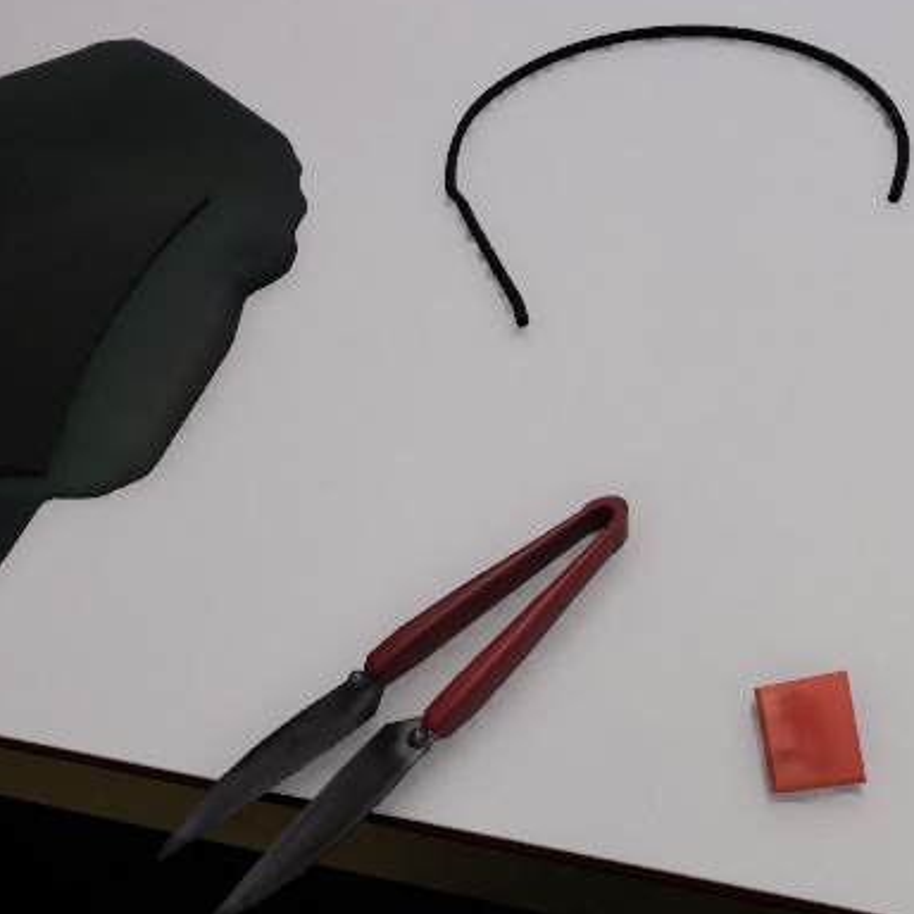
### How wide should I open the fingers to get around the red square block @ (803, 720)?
17 millimetres, roughly.

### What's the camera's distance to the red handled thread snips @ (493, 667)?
Looks like 189 millimetres.

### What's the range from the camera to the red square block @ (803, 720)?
Its depth is about 182 millimetres.

